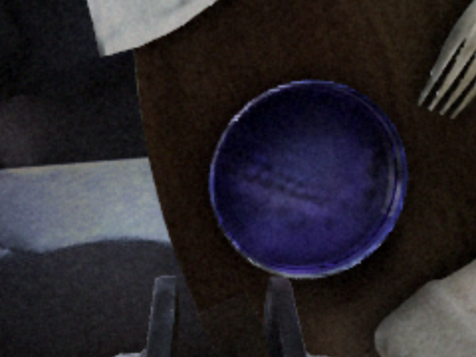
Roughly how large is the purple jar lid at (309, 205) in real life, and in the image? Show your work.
Real size ≈ 9.3 cm
Edges: (309, 81), (309, 277)
Size in the image = 277 - 81 = 196 px
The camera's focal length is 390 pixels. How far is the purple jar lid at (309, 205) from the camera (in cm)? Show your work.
Depth = focal length * real size / size in the image = 390 * 9.3 / 196 = 18.5 cm
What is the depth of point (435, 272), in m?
0.208
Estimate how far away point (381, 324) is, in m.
0.206
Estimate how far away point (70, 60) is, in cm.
69.3
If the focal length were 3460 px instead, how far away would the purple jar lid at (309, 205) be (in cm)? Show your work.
Depth = focal length * real size / size in the image = 3460 * 9.3 / 196 = 164.2 cm
